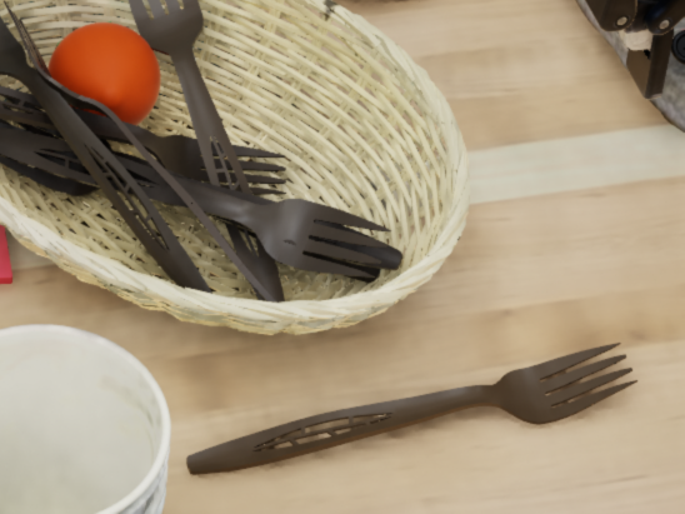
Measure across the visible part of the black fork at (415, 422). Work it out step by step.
Actual size ≈ 16.2 cm
Opposite edges: (204, 473), (632, 370)
Apparent size = √((632 - 204)² + (473 - 370)²) = 440 px
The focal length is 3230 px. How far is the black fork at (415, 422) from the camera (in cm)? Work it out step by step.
Distance = focal length × actual size / apparent size = 3230 × 16.2 / 440 = 118.9 cm
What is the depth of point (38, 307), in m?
1.19
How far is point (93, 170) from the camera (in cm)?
117.6
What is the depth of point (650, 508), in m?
1.14
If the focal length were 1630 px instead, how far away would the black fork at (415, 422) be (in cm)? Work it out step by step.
Distance = focal length × actual size / apparent size = 1630 × 16.2 / 440 = 60.0 cm
